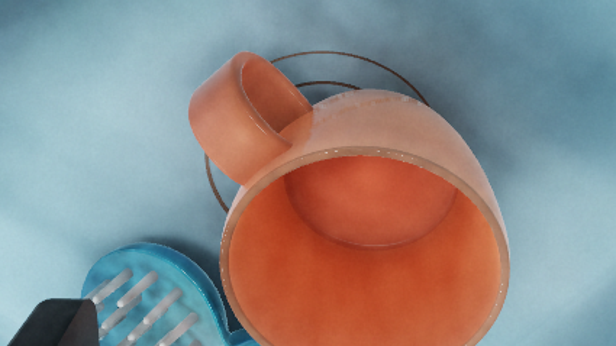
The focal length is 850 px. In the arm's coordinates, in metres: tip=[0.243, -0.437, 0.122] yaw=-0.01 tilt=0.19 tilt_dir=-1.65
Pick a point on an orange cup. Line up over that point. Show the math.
Orange cup: at (345, 232)
Where the gripper would land: (364, 111)
Offset right in the image: about -0.005 m
Offset up in the image: about -0.034 m
Image right, in the arm's axes = (cos(yaw), sin(yaw)) = (cos(-0.01), sin(-0.01)) = (1.000, -0.010)
Image up, in the arm's axes = (-sin(yaw), cos(yaw)) = (0.010, 1.000)
Move = offset right * image right + offset up * image up = -0.005 * (1.000, -0.010) + (-0.034) * (0.010, 1.000) = (-0.005, -0.034) m
Target = tip + move = (0.243, -0.437) + (-0.005, -0.034) = (0.238, -0.471) m
Length of the move = sqrt((-0.005)^2 + (-0.034)^2) = 0.034 m
Lined up already (within 0.02 m)? 0.034 >= 0.02, so no
